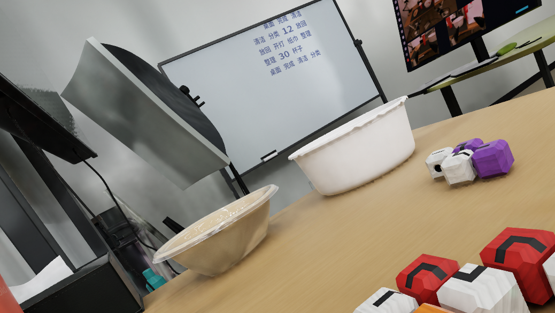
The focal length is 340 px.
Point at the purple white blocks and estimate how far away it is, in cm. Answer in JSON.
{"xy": [482, 162], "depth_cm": 31.5}
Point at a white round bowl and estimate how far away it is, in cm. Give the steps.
Location: (391, 142)
Edges: (308, 178), (409, 125)
Size in the image = sqrt((409 - 308)^2 + (178 - 125)^2) = 114 px
Actual size ≈ 18.9 cm
Depth = focal length * actual size / size in the image = 340 * 18.9 / 114 = 56.4 cm
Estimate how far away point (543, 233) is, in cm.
15.8
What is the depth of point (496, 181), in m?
0.309
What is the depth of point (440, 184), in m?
0.378
